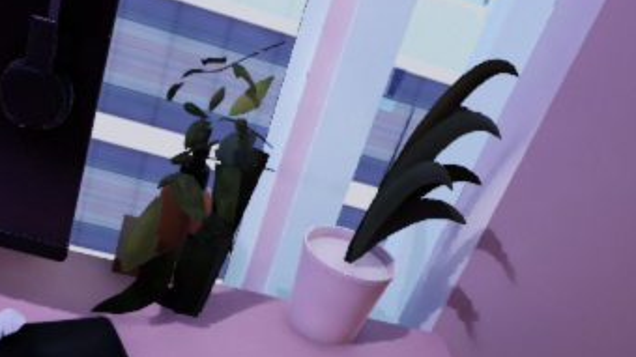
In this picture, how far from the camera is the spot at pixel (x=395, y=214)? -> 38.7 in
Could you estimate how far the plant at (x=352, y=270) is from the camera? -> 39.8 in
Compare the depth of the spot at pixel (x=32, y=208) and the spot at pixel (x=436, y=341); which is closer to the camera? -> The spot at pixel (x=32, y=208)
